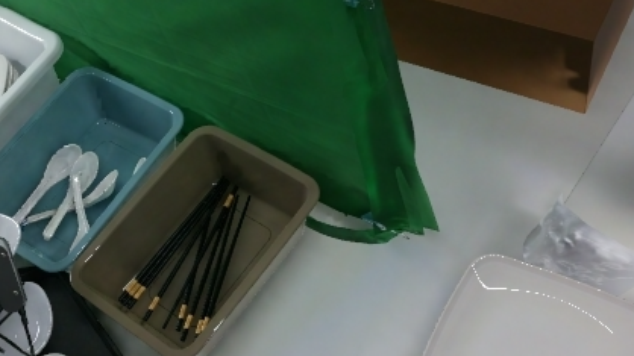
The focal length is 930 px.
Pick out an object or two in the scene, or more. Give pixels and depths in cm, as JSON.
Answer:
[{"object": "brown bin", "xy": [197, 167], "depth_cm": 134.5}]

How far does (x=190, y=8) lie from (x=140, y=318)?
17.22 inches

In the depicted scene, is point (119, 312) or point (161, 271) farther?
point (161, 271)

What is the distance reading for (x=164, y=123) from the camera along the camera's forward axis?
1.385 metres

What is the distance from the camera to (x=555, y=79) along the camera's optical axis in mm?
1313

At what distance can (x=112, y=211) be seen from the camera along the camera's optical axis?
127.4cm

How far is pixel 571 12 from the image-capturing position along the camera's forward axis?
124.4 centimetres

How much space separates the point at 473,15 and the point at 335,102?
290 millimetres

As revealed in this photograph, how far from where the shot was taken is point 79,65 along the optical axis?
1493mm

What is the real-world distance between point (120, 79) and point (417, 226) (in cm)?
50.7

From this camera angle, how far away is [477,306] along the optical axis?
3.877 ft

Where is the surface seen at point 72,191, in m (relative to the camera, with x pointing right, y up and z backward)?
(-0.376, -0.021, -1.403)

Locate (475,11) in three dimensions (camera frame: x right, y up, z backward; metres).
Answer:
(0.215, 0.228, -1.274)

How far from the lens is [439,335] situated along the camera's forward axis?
115.9cm

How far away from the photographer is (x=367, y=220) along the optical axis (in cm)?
125.4

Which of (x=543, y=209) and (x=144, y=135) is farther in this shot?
(x=144, y=135)

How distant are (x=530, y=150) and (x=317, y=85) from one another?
0.381m

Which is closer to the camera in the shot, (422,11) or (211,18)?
(211,18)
